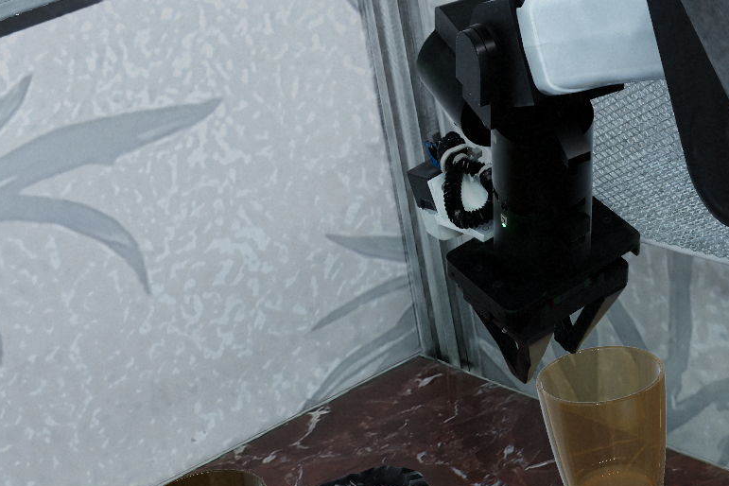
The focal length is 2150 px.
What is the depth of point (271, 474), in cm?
154.5
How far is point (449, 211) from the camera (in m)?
1.297
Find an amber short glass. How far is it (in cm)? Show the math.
Location: (596, 419)
Edges: (548, 434), (666, 429)
Apparent size = sqrt((666 - 548)^2 + (434 - 429)^2) = 118 px
Actual size ≈ 7.6 cm
Distance from the camera = focal length * actual size / apparent size = 2150 * 7.6 / 118 = 138.5 cm
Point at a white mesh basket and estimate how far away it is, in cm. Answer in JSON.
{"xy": [727, 262], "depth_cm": 127.3}
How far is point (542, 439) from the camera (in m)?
1.526
